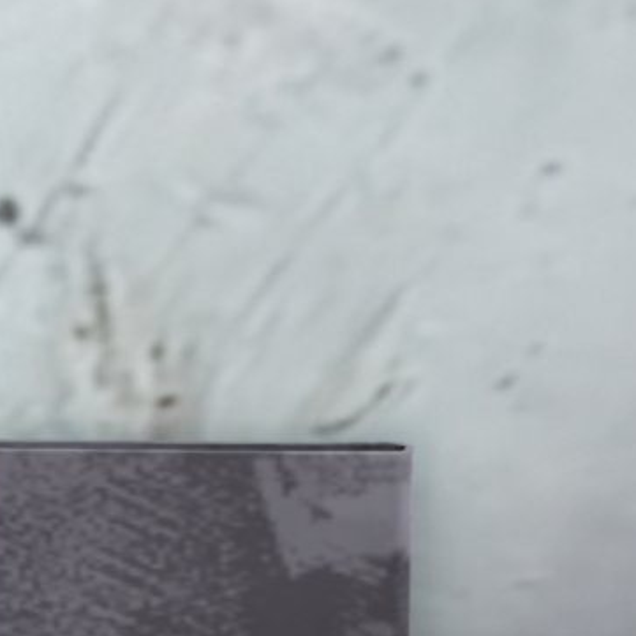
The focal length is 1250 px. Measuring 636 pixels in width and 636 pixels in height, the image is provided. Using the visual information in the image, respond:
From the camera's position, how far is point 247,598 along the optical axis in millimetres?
111

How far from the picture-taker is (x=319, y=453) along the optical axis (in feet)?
0.357

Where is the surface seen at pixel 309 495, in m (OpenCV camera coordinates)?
(-0.001, 0.016, 0.110)

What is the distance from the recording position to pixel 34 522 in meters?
0.109

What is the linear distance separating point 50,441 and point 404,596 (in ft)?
0.114

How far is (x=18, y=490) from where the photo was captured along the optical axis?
109mm

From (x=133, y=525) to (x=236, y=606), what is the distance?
12 mm

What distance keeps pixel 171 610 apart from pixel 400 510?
23mm

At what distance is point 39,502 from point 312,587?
0.025m

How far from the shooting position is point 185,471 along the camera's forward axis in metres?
0.109

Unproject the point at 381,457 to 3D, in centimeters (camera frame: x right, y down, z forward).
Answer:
(0.6, 1.2, 10.9)

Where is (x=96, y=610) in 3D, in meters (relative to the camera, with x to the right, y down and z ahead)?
(-0.020, 0.026, 0.111)

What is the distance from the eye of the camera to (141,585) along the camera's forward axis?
0.111 meters

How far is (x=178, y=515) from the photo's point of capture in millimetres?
110

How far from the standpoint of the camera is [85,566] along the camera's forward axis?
0.110 m

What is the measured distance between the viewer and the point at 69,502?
109 millimetres
